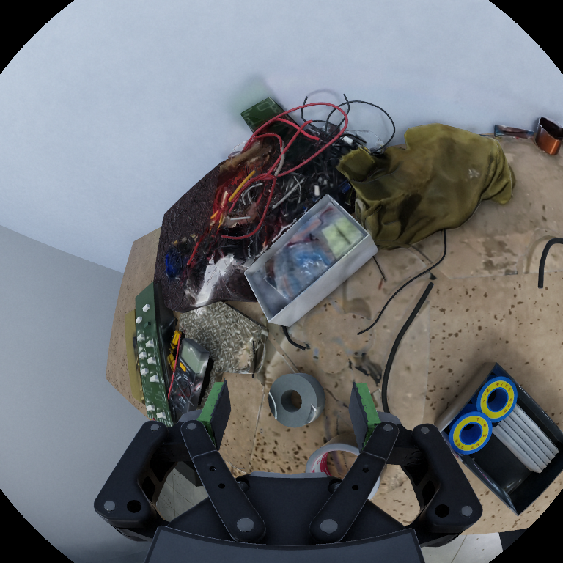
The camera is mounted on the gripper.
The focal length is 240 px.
Quick one: depth of the surface at (372, 443) in centimetres? Answer: 8.2cm.
Quick one: depth of the blue solder spool at (457, 437) in centimetres? Answer: 16.7cm.
Quick one: depth of the silver heat sink at (505, 430) in centimetres? Answer: 14.6cm.
Quick one: depth of the olive cloth at (424, 173) in centimetres? Answer: 25.7cm.
Quick one: depth of the surface at (250, 391) in centimetres? Answer: 38.5cm.
